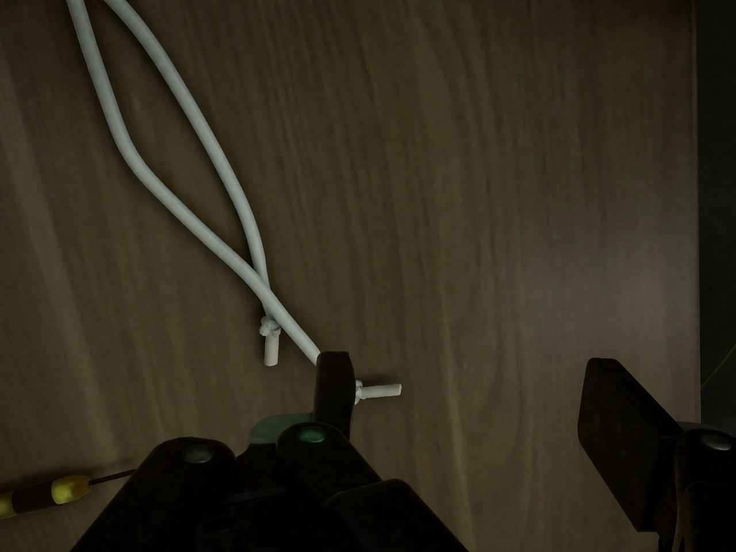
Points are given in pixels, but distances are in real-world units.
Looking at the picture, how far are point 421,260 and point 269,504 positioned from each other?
0.217 metres

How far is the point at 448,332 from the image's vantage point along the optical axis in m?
0.335

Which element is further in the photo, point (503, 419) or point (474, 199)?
point (503, 419)

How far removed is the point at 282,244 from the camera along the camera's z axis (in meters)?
0.319

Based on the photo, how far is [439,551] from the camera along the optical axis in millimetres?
88

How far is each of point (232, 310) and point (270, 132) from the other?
0.272ft

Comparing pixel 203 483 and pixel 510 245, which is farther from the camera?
pixel 510 245

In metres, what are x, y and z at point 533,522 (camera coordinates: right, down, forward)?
(0.086, 0.127, 0.369)

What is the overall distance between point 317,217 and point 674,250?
0.536ft

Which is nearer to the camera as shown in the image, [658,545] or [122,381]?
[658,545]

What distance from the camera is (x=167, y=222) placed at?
12.35 inches

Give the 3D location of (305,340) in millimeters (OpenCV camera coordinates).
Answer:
(-28, 28, 318)

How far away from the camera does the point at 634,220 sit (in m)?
0.322

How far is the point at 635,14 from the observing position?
0.969 feet

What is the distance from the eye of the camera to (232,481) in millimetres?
114

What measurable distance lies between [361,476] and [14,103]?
0.257 meters

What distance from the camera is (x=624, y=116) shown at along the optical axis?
308mm
